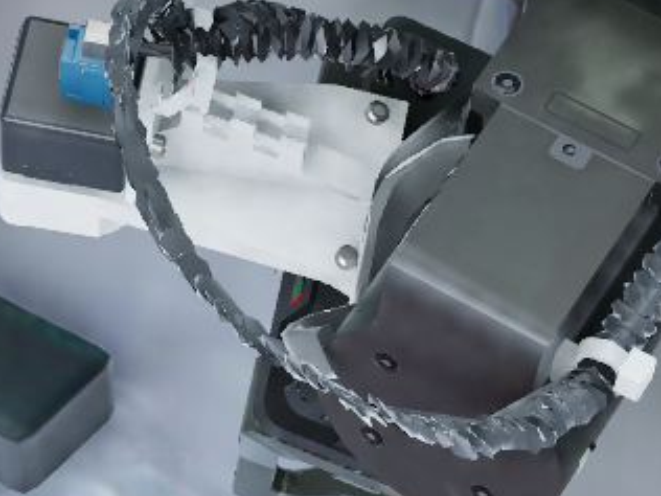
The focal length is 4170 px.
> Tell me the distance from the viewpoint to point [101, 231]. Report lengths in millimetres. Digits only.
964
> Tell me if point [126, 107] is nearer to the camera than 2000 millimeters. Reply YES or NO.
YES
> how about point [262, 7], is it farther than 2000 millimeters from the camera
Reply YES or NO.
NO
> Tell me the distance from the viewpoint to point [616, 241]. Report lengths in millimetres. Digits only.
826
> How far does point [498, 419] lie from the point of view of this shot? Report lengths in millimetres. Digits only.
805
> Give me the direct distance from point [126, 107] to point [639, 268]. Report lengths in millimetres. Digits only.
112
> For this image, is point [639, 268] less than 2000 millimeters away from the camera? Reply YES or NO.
YES
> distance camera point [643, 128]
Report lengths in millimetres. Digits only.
843
